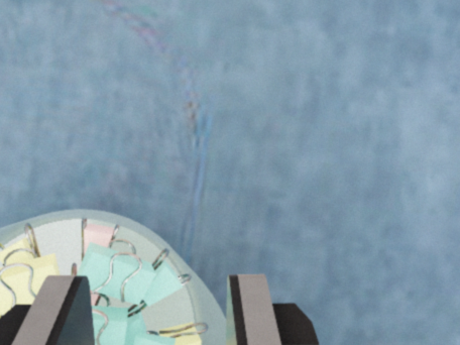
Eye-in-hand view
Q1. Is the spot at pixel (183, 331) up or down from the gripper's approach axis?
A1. down

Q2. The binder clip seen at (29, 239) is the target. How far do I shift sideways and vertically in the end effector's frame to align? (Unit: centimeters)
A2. 4.6 left; 2.1 down

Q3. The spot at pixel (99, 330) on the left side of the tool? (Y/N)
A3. Y

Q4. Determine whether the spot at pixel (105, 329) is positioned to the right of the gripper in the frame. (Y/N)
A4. N

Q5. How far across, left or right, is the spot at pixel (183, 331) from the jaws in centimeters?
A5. 0.2 right

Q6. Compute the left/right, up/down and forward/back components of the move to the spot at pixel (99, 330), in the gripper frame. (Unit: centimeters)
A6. 2.2 left; 3.9 down; 4.8 forward

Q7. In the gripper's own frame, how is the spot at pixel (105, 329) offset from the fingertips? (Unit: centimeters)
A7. 2.0 left; 4.0 down; 4.9 forward

